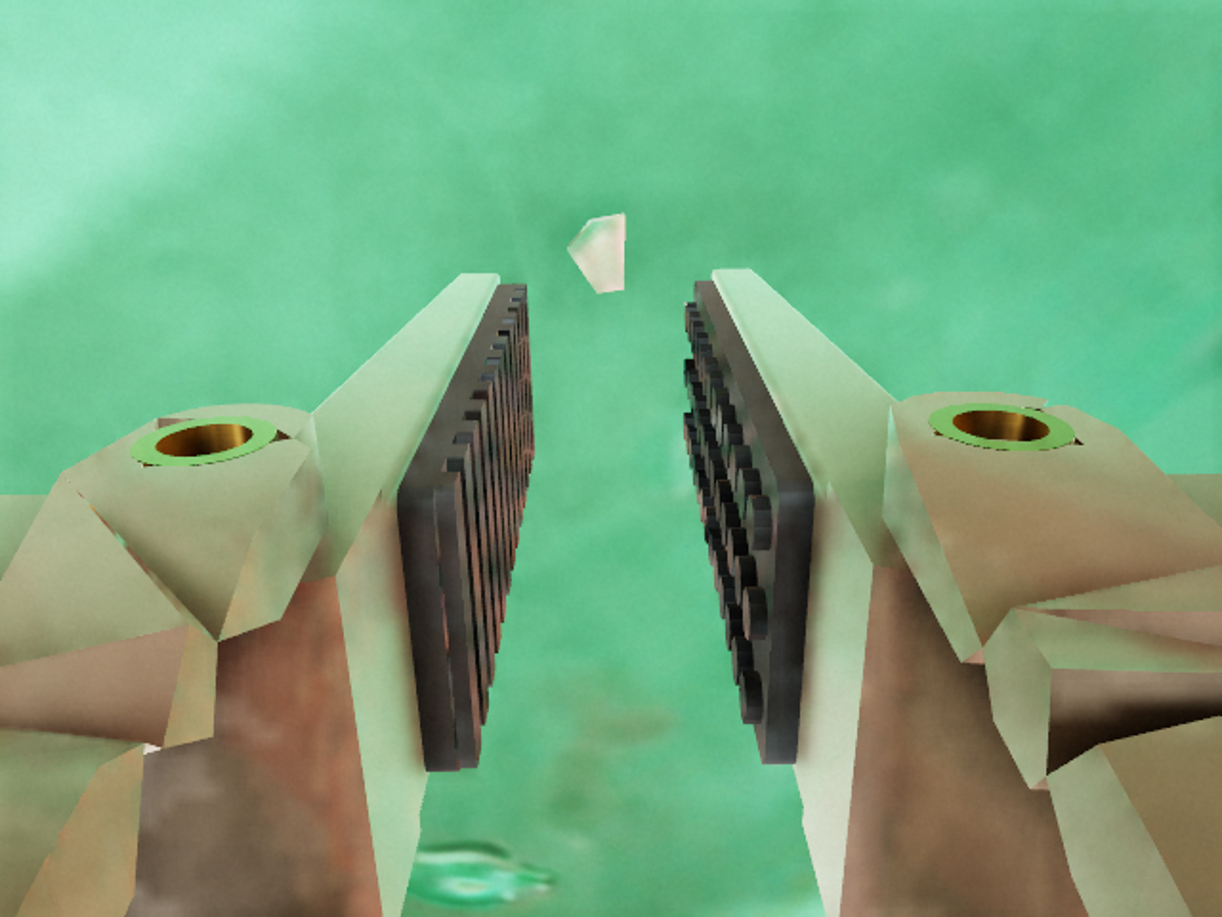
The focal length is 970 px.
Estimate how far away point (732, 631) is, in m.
0.066
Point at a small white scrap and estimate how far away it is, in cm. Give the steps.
Pixel: (600, 235)
Opposite edges: (595, 217), (595, 292)
Size in pixels = 292 − 217 = 75 px
Real size ≈ 1.0 cm
Depth = focal length × real size ÷ size in pixels = 970 × 1.0 ÷ 75 = 12.9 cm
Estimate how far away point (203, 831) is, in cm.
4.4
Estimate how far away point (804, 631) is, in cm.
5.5
